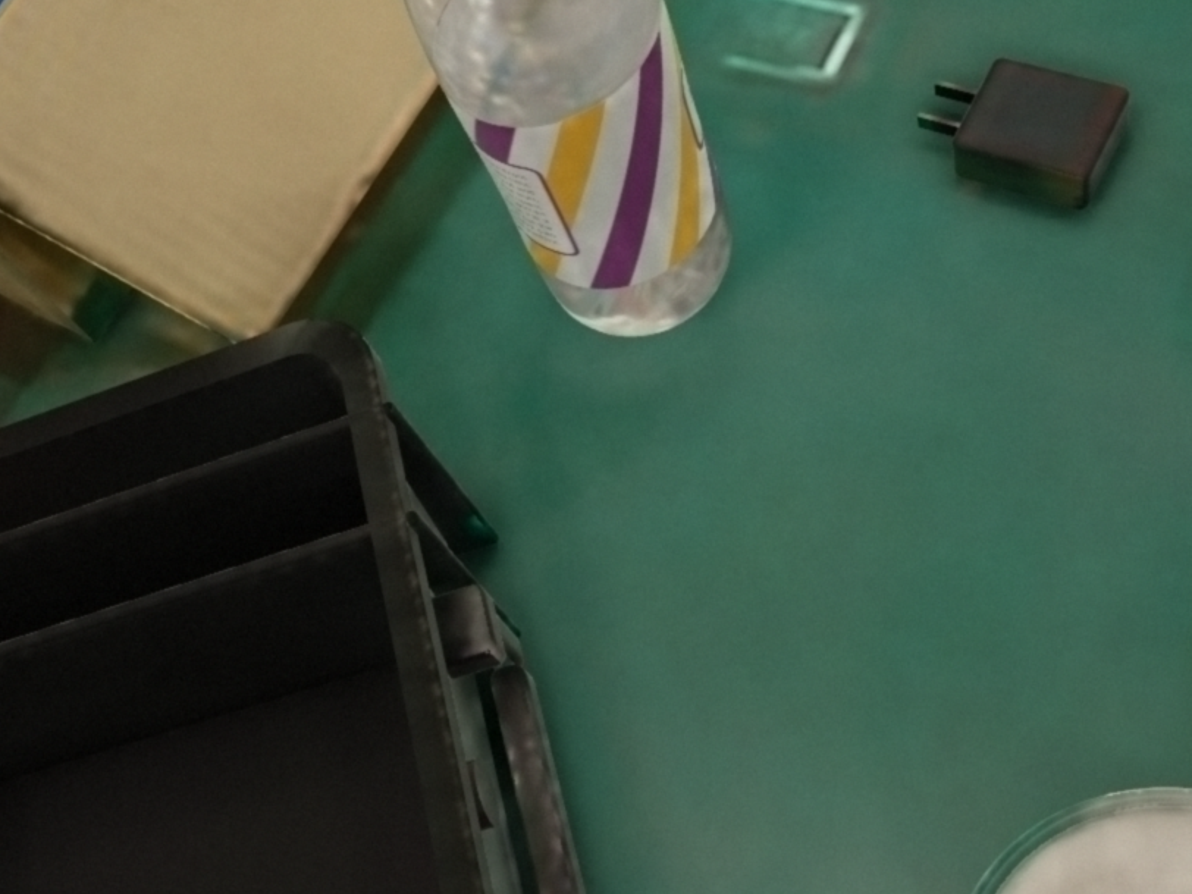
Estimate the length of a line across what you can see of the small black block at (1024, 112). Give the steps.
True size ≈ 3.8 cm
Edge pixels: (1003, 189), (1037, 66)
Size in pixels = √((1037 - 1003)² + (189 - 66)²) = 128 px
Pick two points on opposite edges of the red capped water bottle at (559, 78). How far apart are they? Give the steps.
True size ≈ 6.0 cm
Edge pixels: (461, 121), (673, 30)
Size in pixels = √((673 - 461)² + (121 - 30)²) = 231 px
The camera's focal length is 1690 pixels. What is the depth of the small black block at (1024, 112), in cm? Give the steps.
Distance from the camera = focal length × true size / size in pixels = 1690 × 3.8 / 128 = 50.2 cm
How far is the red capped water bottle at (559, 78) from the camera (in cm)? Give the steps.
Distance from the camera = focal length × true size / size in pixels = 1690 × 6.0 / 231 = 43.9 cm
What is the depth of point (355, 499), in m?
0.490
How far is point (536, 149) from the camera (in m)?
0.445
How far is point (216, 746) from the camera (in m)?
0.524
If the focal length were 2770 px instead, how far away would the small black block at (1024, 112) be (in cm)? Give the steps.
Distance from the camera = focal length × true size / size in pixels = 2770 × 3.8 / 128 = 82.2 cm
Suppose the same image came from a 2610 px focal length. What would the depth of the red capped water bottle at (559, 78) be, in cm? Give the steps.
Distance from the camera = focal length × true size / size in pixels = 2610 × 6.0 / 231 = 67.8 cm
